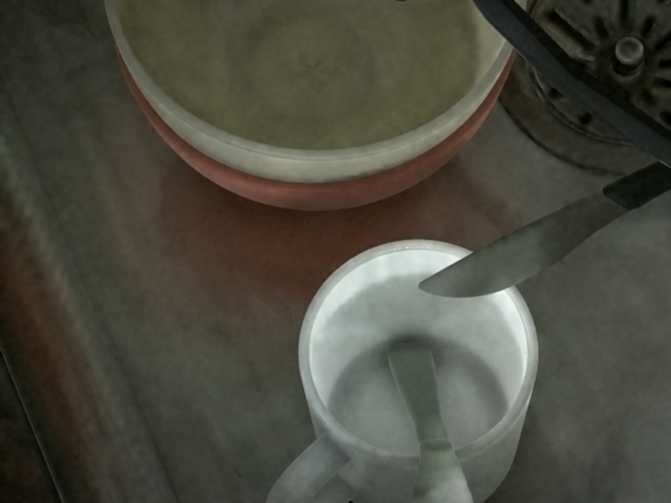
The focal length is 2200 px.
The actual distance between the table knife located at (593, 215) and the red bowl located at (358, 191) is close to 17 cm.
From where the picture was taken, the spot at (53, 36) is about 88 cm away.
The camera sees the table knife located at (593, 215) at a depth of 61 cm.
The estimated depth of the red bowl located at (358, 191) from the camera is 78 cm.
